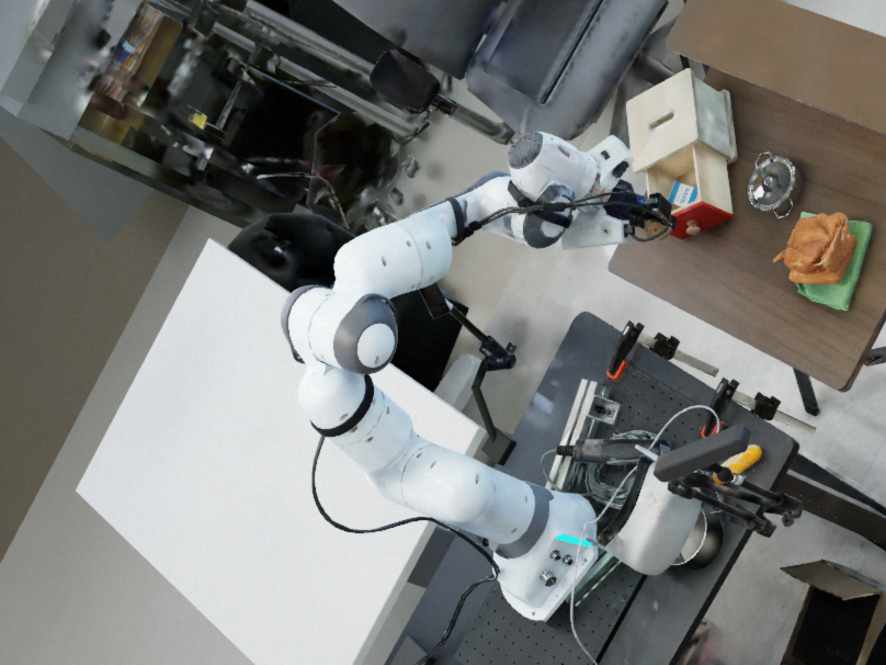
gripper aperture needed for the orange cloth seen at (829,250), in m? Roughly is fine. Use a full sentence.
A gripper closing on the orange cloth seen at (829,250) needs an opening of about 0.1 m.

